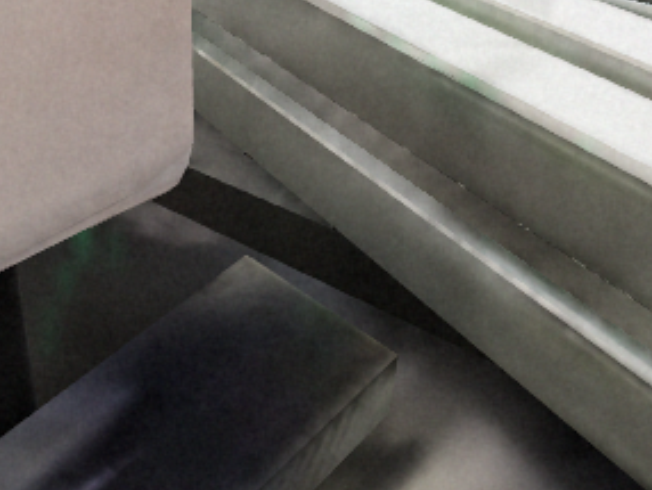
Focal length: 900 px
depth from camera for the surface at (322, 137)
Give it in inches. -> 6.3 in
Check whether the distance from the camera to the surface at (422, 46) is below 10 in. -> yes
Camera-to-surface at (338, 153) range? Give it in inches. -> 6.1 in
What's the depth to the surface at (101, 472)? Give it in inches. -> 4.5 in
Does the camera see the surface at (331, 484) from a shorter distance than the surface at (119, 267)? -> yes
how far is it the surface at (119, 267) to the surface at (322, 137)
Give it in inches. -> 1.9 in
